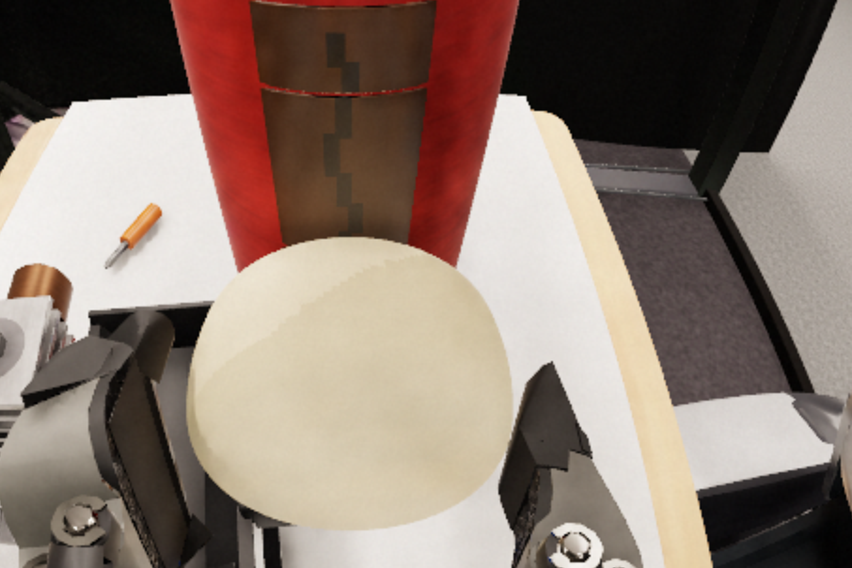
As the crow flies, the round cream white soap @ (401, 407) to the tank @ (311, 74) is 5.4 cm.
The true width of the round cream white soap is 5.9 cm.
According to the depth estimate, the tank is 8.2 cm from the camera.
